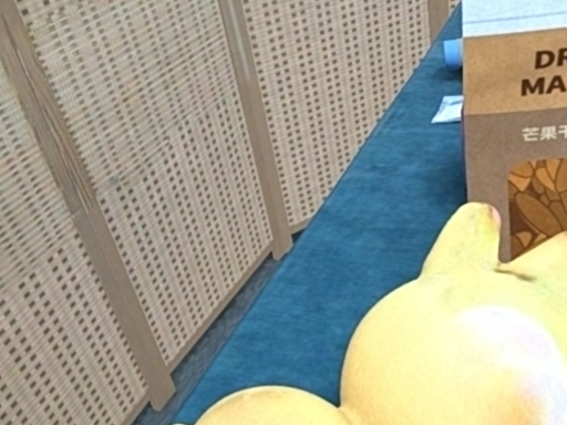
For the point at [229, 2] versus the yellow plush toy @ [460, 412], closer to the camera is the yellow plush toy @ [460, 412].
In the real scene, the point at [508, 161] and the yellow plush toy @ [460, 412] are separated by 156 mm, point to point.
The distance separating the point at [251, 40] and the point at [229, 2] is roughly 94 mm.
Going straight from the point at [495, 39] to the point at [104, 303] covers 1045 mm.
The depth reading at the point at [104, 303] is 1247 mm.
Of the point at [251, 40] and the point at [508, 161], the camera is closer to the point at [508, 161].
